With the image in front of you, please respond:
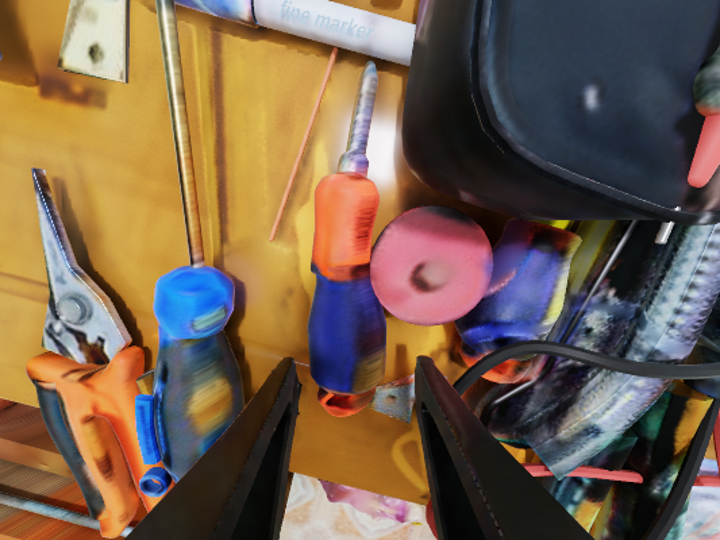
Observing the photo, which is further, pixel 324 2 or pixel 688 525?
pixel 688 525

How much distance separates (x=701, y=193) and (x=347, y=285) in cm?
9.0

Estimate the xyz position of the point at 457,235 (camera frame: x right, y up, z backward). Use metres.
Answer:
(0.033, 0.012, -0.094)

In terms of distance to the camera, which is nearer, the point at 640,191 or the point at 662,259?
the point at 640,191

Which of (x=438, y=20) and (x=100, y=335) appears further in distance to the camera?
(x=100, y=335)

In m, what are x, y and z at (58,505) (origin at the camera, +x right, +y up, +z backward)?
(-0.265, -0.206, -0.215)

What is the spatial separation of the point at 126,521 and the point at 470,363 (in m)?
0.192

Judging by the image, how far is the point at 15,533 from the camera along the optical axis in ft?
0.627

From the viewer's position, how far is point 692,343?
0.318 feet

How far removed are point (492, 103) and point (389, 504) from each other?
0.787m

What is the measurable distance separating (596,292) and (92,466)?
23.6cm

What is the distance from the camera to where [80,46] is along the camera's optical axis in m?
0.100

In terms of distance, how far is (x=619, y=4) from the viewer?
54mm

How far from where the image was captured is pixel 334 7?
0.094 meters

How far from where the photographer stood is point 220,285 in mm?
97

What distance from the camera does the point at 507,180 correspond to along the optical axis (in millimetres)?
71

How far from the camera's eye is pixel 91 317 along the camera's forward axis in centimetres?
11.1
